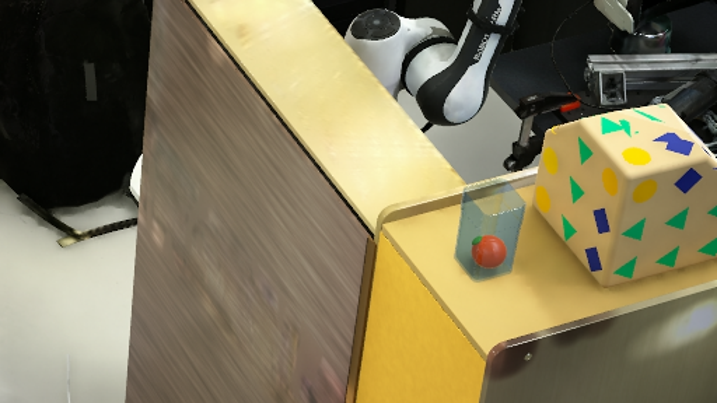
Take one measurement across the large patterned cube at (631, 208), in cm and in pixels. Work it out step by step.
Physical span ≈ 21.0 cm
Edge pixels: (606, 113), (650, 276)
Span in the image = √((650 - 606)² + (276 - 113)²) = 169 px
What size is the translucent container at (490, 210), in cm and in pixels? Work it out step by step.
Physical span ≈ 12.5 cm
Edge pixels: (483, 281), (496, 178)
Span in the image = √((496 - 483)² + (281 - 178)²) = 104 px
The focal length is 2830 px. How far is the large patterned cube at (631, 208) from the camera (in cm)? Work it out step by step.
Distance = focal length · physical span / span in the image = 2830 · 21.0 / 169 = 351.7 cm
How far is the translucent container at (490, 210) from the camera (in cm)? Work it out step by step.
Distance = focal length · physical span / span in the image = 2830 · 12.5 / 104 = 340.1 cm
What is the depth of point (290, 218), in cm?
367.9
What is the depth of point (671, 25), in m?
4.306
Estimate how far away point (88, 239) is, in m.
4.942
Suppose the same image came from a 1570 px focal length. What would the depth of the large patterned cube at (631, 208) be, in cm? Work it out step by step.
Distance = focal length · physical span / span in the image = 1570 · 21.0 / 169 = 195.1 cm
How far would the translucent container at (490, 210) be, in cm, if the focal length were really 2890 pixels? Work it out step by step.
Distance = focal length · physical span / span in the image = 2890 · 12.5 / 104 = 347.4 cm
